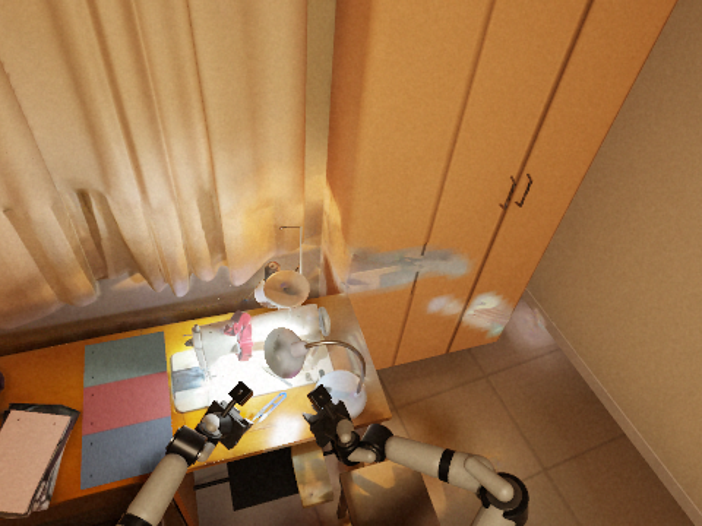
Depth of point (666,174) minus depth of the light pink fabric swatch near (21,474)? Reply in plain English.
=> My estimate is 0.57 meters.
Of the two, point (650,377) and point (15,455), which is closest to the camera? Reply in plain English.
=> Point (15,455) is the nearer one.
At what distance from the camera does point (202,345) appear? Reply in plain English.
=> 1.27 meters or so.
Which object has the greater depth, point (674,187) or point (594,329)? Reply in plain English.
=> Point (594,329) is deeper.
